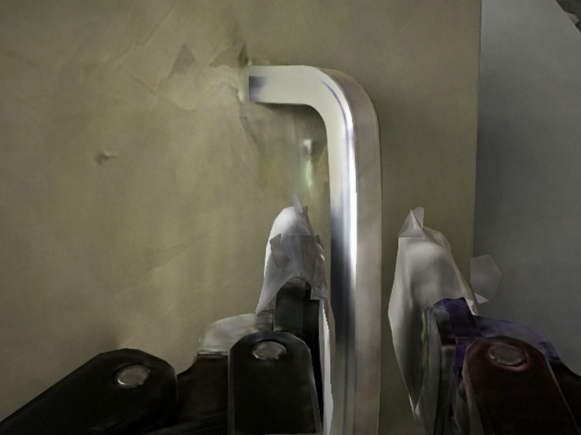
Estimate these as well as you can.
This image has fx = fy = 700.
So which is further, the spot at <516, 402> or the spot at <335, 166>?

spot at <335, 166>

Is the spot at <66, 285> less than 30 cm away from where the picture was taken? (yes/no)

Yes.

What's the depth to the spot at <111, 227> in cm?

13.4

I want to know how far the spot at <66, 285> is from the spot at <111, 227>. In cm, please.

1.4

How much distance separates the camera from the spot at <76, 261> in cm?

12.9

